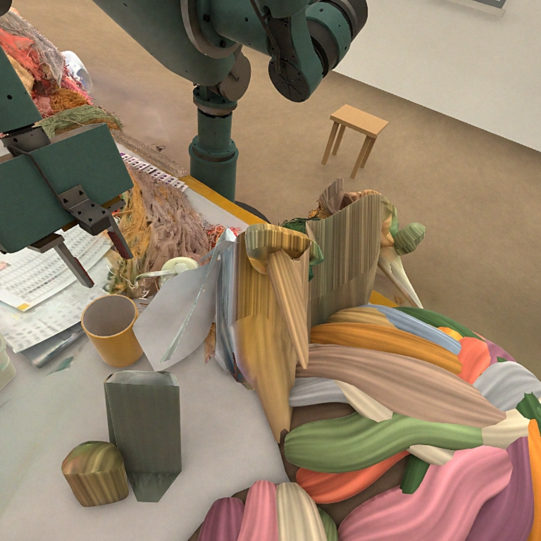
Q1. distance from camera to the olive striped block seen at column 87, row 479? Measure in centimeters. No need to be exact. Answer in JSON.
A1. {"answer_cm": 40}

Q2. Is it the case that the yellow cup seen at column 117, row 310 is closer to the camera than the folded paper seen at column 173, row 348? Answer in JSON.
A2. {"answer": false}

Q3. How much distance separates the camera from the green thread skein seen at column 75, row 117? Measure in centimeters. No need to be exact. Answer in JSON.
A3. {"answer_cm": 103}

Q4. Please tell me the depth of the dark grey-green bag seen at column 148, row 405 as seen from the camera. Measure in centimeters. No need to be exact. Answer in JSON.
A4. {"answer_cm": 38}

